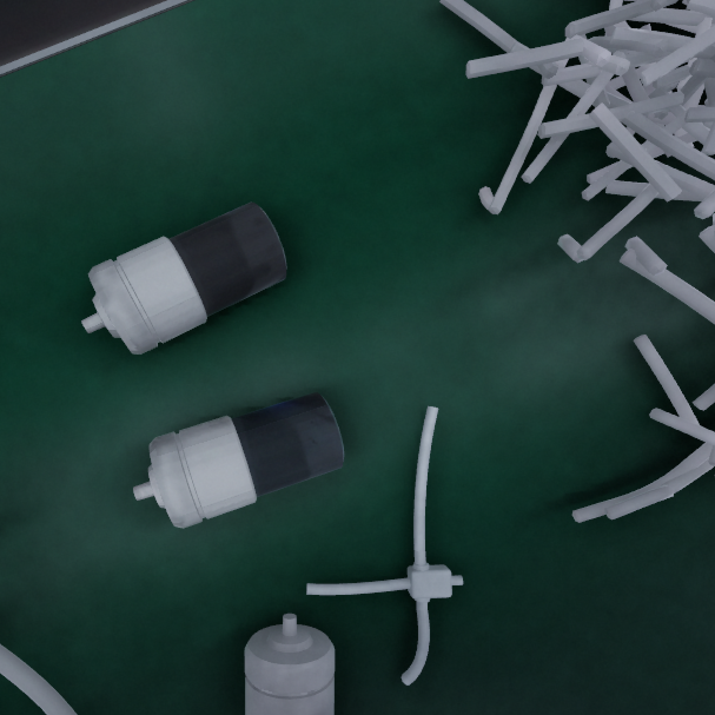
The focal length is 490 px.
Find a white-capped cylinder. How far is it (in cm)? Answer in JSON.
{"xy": [191, 480], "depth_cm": 13.0}
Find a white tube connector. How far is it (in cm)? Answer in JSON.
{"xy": [437, 582], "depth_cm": 15.6}
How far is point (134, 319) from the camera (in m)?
0.13
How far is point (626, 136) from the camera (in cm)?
12.3
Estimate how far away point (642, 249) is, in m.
0.12
